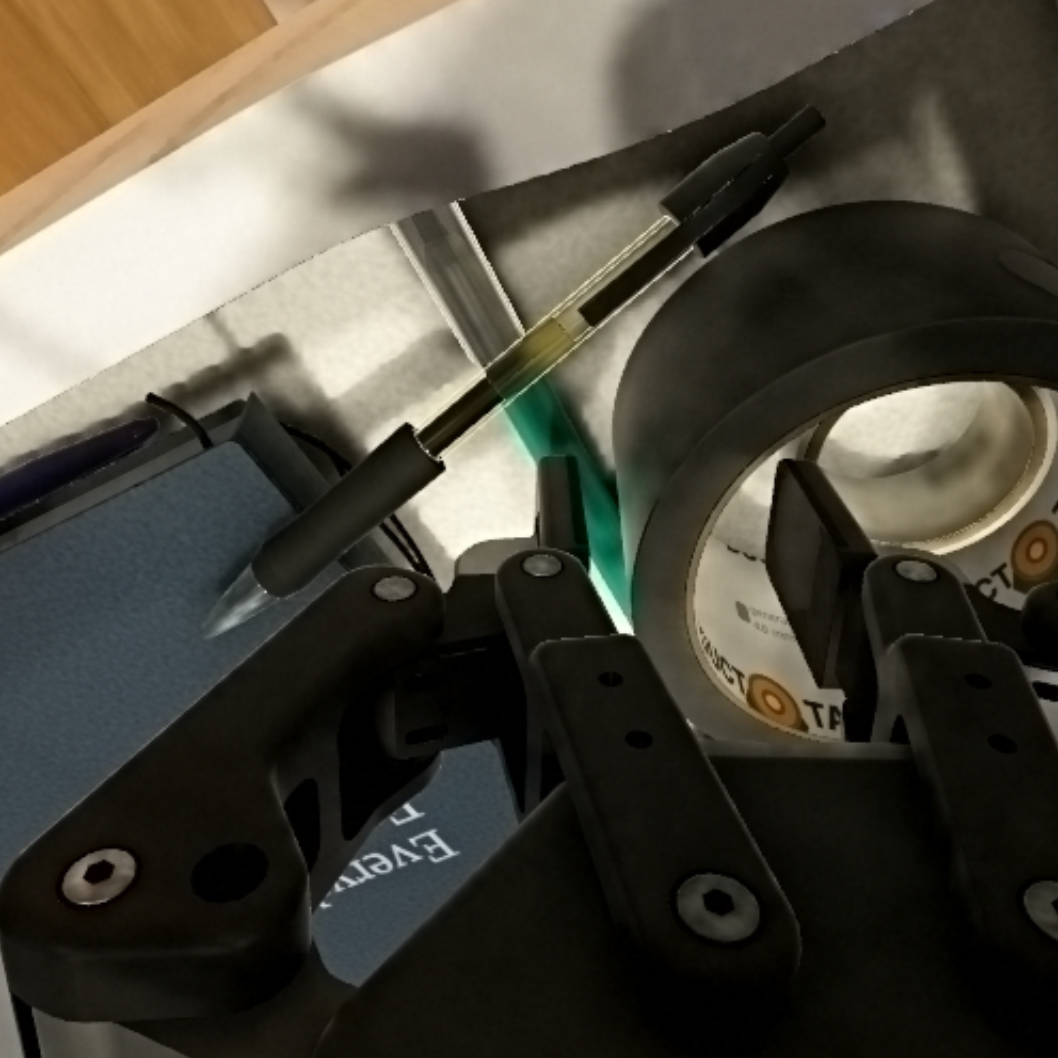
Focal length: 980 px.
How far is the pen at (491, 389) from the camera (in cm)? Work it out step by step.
True size ≈ 14.2 cm
Edge pixels: (200, 636), (819, 113)
Size in the image = √((819 - 200)² + (636 - 113)²) = 810 px
Depth = focal length × true size / size in the image = 980 × 14.2 / 810 = 17.2 cm
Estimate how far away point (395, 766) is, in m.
0.12
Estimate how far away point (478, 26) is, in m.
0.08
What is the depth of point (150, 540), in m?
0.18
